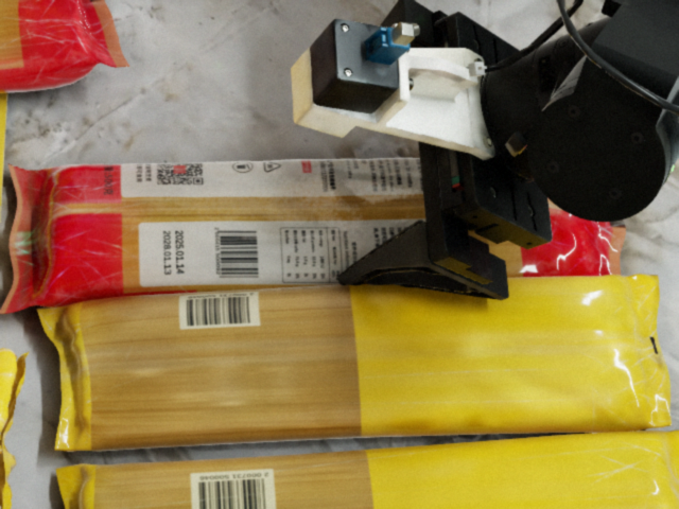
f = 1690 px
How far apart, point to point, are the yellow pasta bag @ (x=126, y=380) and the spot at (x=384, y=314)?

12.6 cm.

What's the distance from my viewpoint to the yellow pasta bag @ (x=126, y=380)?

78.9 cm.

How far does the spot at (x=158, y=156) lie from the point of view of this shot?

89.3 cm.

Which would the camera see as farther away: the spot at (x=41, y=118) or the spot at (x=668, y=112)?

The spot at (x=41, y=118).

